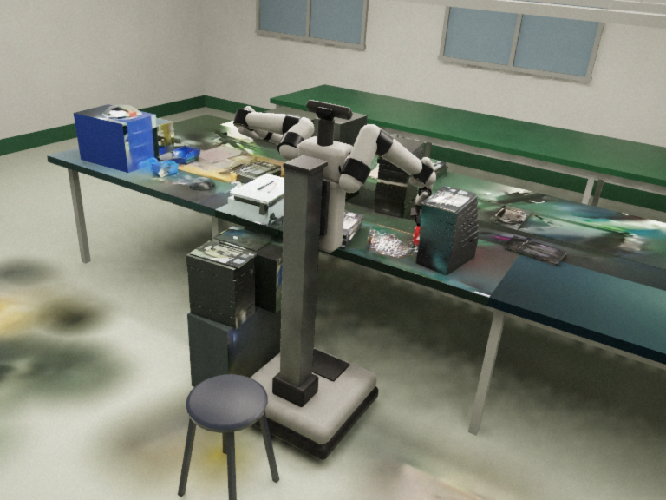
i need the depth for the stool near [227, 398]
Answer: 6.8 ft.
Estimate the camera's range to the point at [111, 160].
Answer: 10.7 ft.
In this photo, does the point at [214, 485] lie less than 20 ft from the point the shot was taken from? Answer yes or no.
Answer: Yes.
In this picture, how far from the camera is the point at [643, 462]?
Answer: 8.3 ft.
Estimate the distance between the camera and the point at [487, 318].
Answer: 11.5 ft.
